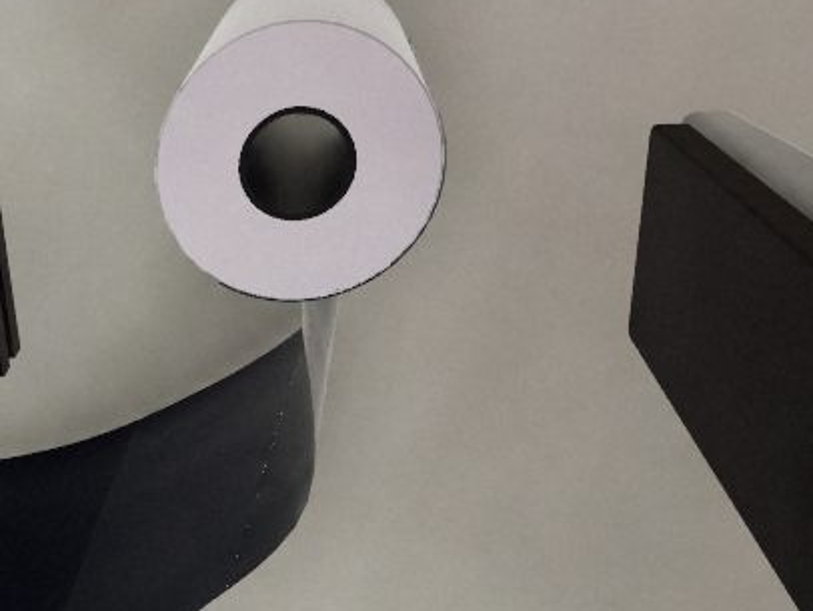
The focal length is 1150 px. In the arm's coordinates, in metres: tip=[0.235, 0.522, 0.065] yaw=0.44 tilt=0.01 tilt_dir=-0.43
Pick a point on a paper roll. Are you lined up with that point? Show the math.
Paper roll: pixel (155, 515)
Spot straight below the gripper: (316, 75)
Offset right in the image ≈ -0.025 m
Offset up in the image ≈ -0.061 m
Image right, in the arm's axes = (cos(yaw), sin(yaw)) = (cos(0.44), sin(0.44)) = (0.905, 0.426)
Image up, in the arm's axes = (-sin(yaw), cos(yaw)) = (-0.426, 0.905)
Move = offset right × image right + offset up × image up = -0.025 × (0.905, 0.426) + (-0.061) × (-0.426, 0.905) = (0.003, -0.066) m
Goal = tip + move = (0.235, 0.522) + (0.003, -0.066) = (0.238, 0.456) m
Distance to move = √(0.003² + (-0.066)²) = 0.066 m
Lined up (within 0.02 m)? 0.066 ≥ 0.02, so no
